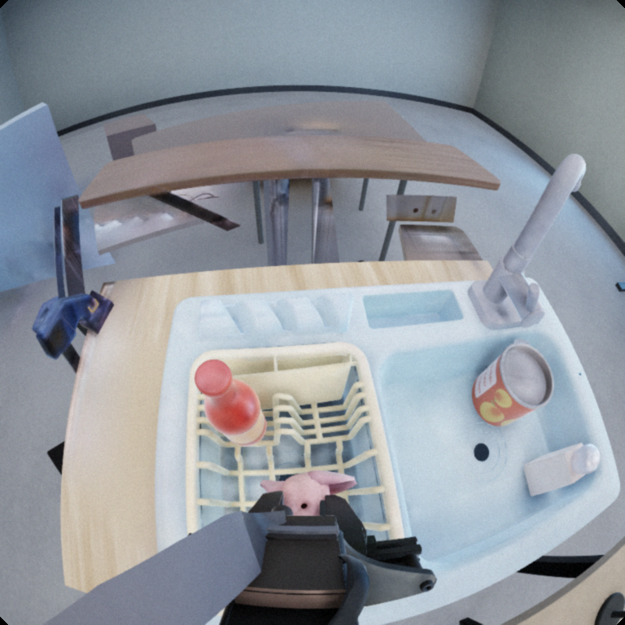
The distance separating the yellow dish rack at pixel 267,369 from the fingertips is 11.5 centimetres.
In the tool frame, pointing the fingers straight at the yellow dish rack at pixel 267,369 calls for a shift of 3.0 centimetres to the left and 7.2 centimetres up.
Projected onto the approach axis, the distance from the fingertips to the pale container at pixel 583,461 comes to 1.1 centimetres.
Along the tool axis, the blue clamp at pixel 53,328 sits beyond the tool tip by 9.9 centimetres.
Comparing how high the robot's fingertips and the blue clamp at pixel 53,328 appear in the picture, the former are lower.
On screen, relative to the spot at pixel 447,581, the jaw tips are higher.
